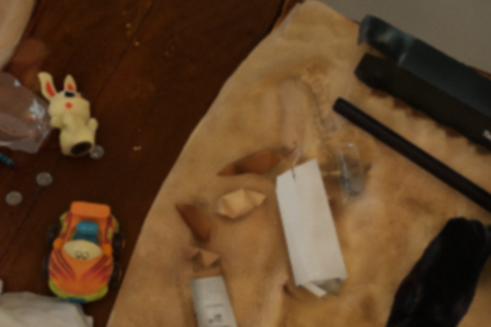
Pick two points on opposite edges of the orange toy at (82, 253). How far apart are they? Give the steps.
Physical size ~ 12.5 cm
Edge pixels: (78, 302), (88, 203)
Size in pixels = sqrt((88 - 78)**2 + (302 - 203)**2) = 100 px
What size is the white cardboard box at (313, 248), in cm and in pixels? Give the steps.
Physical size ~ 17.6 cm
Edge pixels: (293, 166), (325, 294)
Size in pixels = sqrt((325 - 293)**2 + (294 - 166)**2) = 132 px
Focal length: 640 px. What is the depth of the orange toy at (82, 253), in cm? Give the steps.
Depth = focal length * physical size / size in pixels = 640 * 12.5 / 100 = 80.0 cm
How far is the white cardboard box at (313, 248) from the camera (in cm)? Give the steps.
Depth = focal length * physical size / size in pixels = 640 * 17.6 / 132 = 85.3 cm
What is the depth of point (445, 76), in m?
1.004
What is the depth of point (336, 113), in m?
1.022
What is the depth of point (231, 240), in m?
0.892
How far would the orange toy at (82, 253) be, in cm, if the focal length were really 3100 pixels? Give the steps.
Depth = focal length * physical size / size in pixels = 3100 * 12.5 / 100 = 387.5 cm
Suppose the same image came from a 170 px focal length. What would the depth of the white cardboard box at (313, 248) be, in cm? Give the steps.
Depth = focal length * physical size / size in pixels = 170 * 17.6 / 132 = 22.7 cm
